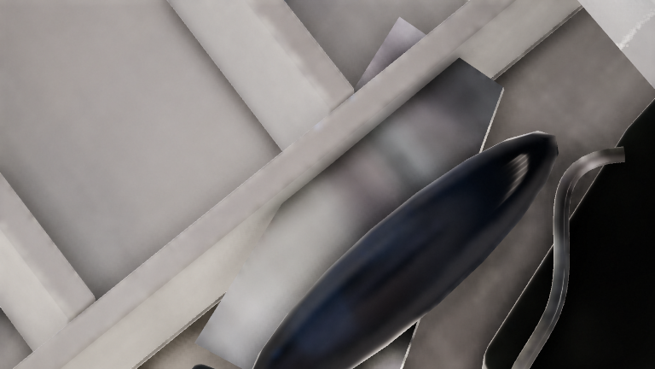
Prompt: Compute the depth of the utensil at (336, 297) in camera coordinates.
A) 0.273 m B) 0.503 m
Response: B

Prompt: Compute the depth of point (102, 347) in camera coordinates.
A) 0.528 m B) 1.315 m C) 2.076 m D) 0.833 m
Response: A

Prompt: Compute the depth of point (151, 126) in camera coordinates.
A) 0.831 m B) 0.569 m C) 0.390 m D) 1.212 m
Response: B

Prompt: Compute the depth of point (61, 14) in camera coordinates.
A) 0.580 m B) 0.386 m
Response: A

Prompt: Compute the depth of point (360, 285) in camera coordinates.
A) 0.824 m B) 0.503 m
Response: B

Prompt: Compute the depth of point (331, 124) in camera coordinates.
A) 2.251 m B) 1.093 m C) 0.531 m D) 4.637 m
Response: C

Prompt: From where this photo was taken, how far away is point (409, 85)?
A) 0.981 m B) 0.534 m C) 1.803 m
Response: B

